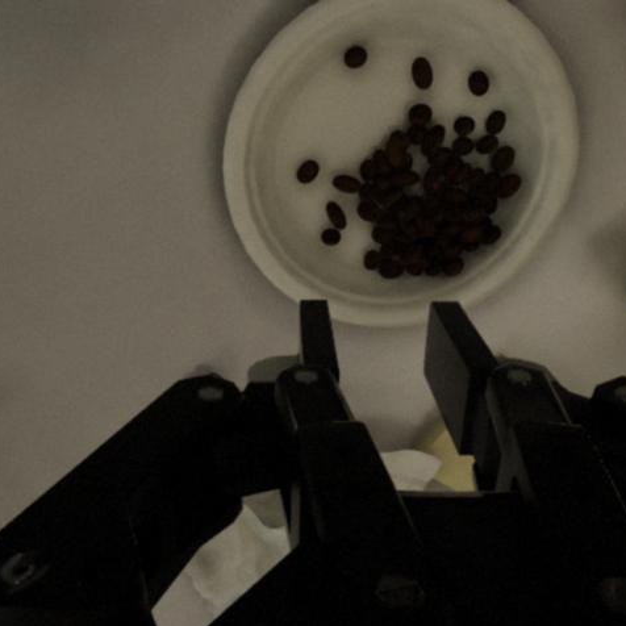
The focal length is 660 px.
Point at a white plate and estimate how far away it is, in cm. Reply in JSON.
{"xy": [276, 129], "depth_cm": 28.9}
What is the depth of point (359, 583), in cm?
7.6
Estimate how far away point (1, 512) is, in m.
0.395
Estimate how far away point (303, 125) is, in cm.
29.0
